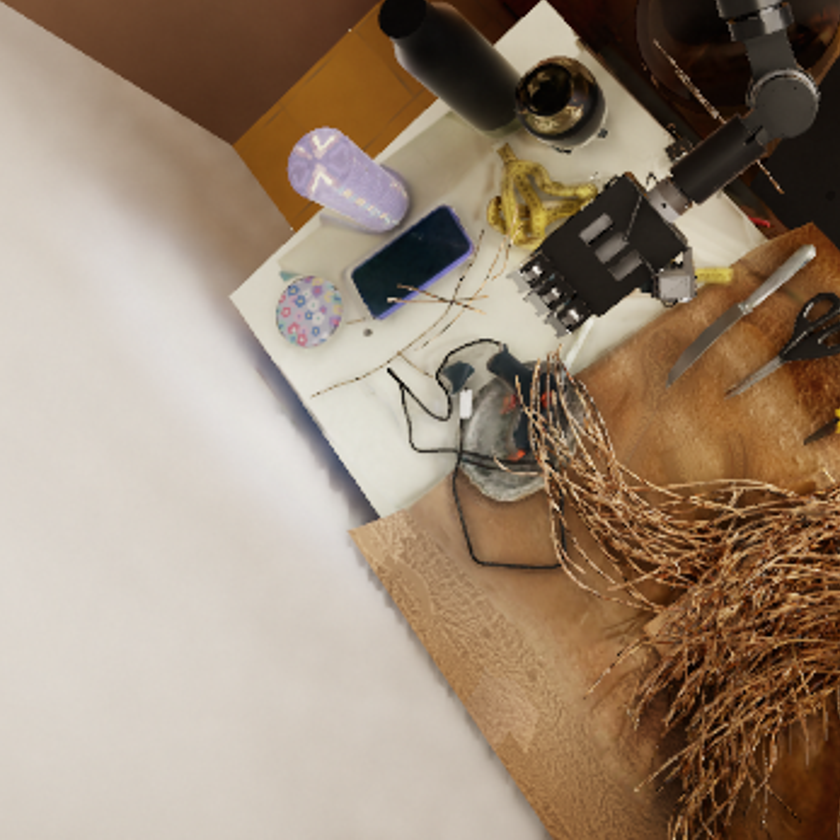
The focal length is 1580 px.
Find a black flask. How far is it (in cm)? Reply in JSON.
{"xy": [465, 68], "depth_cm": 181.4}
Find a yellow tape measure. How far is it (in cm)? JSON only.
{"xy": [533, 211], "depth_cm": 192.8}
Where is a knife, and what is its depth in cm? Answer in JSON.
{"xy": [700, 340], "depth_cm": 179.8}
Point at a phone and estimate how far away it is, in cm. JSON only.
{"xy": [434, 243], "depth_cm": 198.6}
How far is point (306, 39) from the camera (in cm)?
291.4
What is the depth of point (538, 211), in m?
1.927
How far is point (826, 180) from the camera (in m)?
2.064
